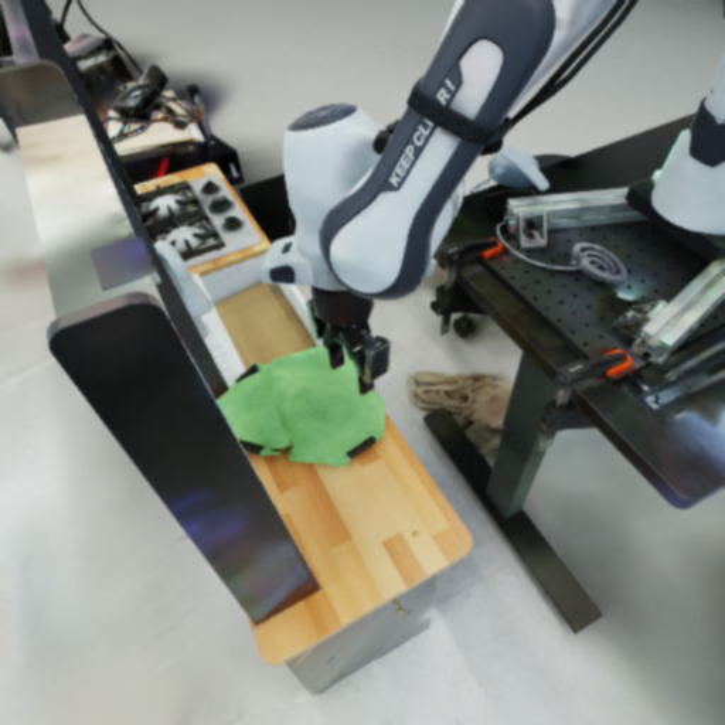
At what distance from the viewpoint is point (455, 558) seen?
671 millimetres

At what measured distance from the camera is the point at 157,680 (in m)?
1.106

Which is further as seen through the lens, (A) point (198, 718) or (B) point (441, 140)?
(A) point (198, 718)

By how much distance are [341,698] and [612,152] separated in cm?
120.0

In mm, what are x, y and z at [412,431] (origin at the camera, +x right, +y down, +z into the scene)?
(139, 190, 1461)

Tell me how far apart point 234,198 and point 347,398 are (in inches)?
24.59

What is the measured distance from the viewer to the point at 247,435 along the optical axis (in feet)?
2.628

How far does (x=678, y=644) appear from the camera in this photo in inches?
43.21

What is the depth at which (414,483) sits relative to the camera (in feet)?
2.427

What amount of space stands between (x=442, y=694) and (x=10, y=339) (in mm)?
1690

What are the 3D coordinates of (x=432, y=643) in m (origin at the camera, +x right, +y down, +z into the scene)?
(0.149, 0.597, 1.123)

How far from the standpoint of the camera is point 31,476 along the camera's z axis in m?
1.433

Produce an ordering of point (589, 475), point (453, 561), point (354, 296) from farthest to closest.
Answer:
point (589, 475)
point (453, 561)
point (354, 296)

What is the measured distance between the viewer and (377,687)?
1078mm

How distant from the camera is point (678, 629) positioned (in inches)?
43.93

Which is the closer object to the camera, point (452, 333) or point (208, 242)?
point (208, 242)

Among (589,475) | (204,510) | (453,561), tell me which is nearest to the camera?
(204,510)

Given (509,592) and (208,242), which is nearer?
(208,242)

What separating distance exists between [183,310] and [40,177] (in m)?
0.288

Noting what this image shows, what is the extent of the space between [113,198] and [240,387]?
46.9cm

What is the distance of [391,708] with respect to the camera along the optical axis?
105.3 centimetres

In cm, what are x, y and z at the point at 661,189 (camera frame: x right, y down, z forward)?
(43.2, -25.0, 76.3)

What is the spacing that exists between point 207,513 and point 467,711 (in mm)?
911
